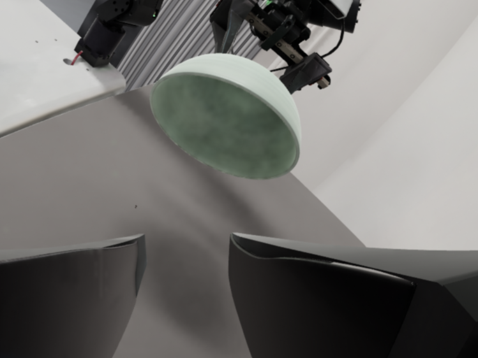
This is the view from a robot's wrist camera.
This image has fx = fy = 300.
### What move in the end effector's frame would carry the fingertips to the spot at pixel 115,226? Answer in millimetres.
The gripper should go 81 millimetres left, 80 millimetres down and 194 millimetres forward.

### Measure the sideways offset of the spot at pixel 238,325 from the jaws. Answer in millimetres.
Around 48 millimetres right.

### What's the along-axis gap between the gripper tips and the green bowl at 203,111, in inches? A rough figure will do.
9 inches from the fingertips.

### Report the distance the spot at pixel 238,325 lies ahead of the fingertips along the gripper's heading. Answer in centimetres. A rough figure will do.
Close to 17 centimetres.

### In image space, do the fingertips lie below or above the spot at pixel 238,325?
The fingertips appear above the spot at pixel 238,325 in the picture.

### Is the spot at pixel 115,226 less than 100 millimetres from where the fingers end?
no

